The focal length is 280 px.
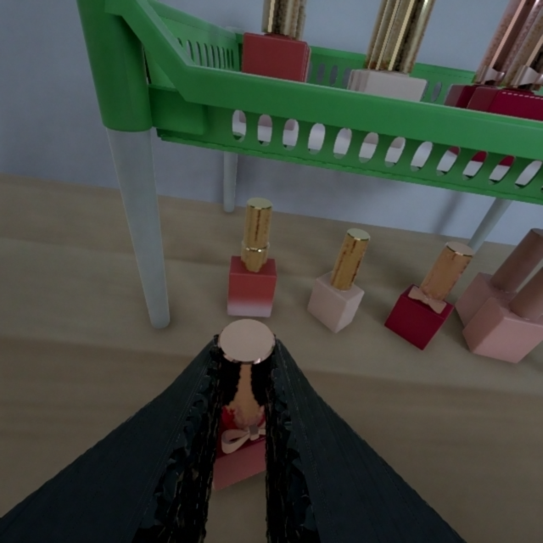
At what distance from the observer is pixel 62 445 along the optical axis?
127mm

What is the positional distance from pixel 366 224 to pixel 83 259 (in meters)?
0.307

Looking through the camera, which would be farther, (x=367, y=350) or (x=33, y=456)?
(x=367, y=350)

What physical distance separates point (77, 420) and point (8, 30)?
0.353m

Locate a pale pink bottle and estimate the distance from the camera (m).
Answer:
(338,310), 0.190 m

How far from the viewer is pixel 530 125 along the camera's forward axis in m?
0.089

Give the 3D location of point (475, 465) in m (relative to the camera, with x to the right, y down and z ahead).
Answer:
(0.105, 0.099, 0.143)

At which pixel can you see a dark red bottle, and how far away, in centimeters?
(410, 316), 19.4 centimeters

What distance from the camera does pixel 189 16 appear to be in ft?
0.466

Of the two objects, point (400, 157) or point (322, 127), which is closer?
point (400, 157)

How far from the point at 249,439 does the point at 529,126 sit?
139 mm

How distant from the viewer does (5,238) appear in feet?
0.784

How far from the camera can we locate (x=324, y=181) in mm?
327

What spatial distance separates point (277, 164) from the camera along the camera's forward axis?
318mm

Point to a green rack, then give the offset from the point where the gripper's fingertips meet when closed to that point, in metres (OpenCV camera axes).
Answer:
(174, 80), offset (-0.024, -0.092, -0.002)

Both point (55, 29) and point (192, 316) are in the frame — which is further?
point (55, 29)

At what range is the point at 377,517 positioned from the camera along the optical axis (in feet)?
0.110

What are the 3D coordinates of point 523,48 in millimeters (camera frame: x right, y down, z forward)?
(119, -105, 131)

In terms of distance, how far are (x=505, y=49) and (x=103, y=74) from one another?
20.2cm

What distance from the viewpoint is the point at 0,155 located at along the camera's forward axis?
32.8 cm
